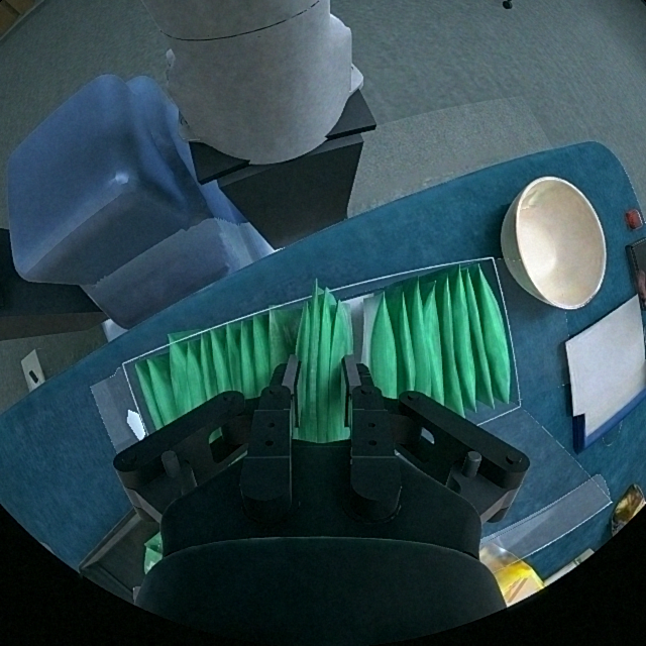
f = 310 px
**Distance, point (381, 339) to point (207, 378)?
(a) 105 millimeters
(b) 909 millimeters
(c) 442 millimeters
(d) 215 millimeters**
(a) 105 millimeters

**Is it point (407, 599) or point (207, 378) that's farther from the camera?
(a) point (407, 599)
(b) point (207, 378)**
(b) point (207, 378)

**At what distance from the camera does point (91, 564) appear?
(a) 524 millimeters
(b) 264 millimeters
(c) 372 millimeters
(d) 187 millimeters**
(b) 264 millimeters

**What's the depth of point (505, 186) in this frame?
(a) 254 millimeters
(b) 168 millimeters**
(a) 254 millimeters

